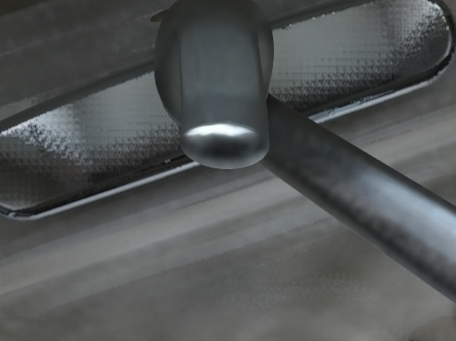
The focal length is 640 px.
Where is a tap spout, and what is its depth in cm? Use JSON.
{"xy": [405, 234], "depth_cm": 22.1}
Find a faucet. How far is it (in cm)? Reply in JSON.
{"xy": [20, 152], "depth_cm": 31.7}
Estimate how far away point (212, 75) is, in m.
0.14
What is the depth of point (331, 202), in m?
0.24
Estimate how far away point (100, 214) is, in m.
0.33
